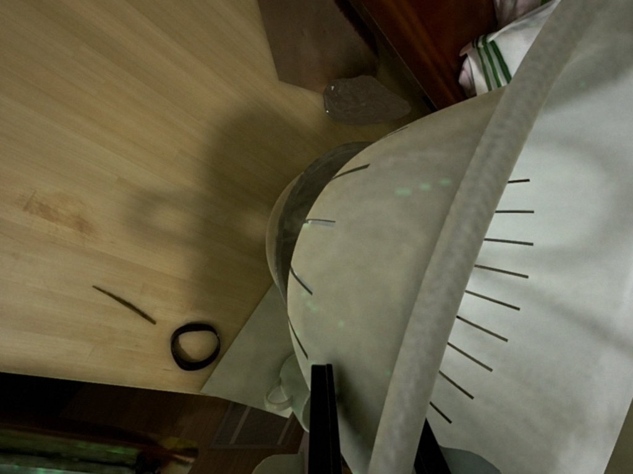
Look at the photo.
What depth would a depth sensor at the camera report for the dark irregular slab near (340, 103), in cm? 40.9
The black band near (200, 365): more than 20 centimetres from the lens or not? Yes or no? yes
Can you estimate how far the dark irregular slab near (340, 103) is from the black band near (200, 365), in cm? 44.9
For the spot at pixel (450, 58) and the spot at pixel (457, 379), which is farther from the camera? spot at pixel (450, 58)
